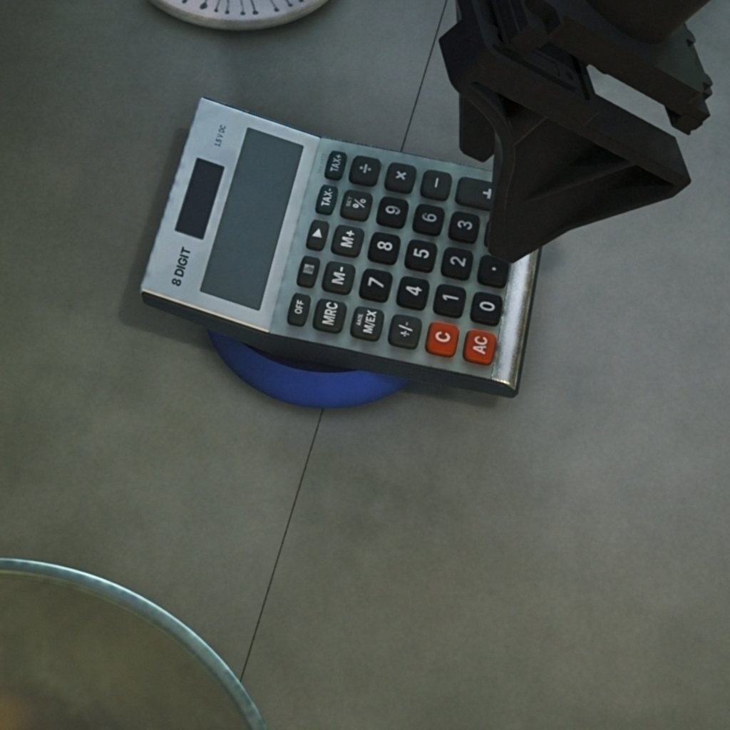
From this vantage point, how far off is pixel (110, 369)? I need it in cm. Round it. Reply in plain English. It's roughly 73 centimetres from the lens.
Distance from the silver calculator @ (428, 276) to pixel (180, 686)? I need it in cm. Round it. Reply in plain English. Close to 20 centimetres.
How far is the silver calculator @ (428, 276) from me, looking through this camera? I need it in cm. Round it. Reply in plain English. It's 72 centimetres away.
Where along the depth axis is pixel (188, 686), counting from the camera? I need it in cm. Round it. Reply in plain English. I'd estimate 59 centimetres.
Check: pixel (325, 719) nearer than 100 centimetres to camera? Yes
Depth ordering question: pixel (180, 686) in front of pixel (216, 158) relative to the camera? Yes
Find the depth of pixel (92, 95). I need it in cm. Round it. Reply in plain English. Roughly 82 centimetres from the viewpoint.
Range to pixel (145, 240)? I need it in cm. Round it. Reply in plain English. About 77 centimetres.
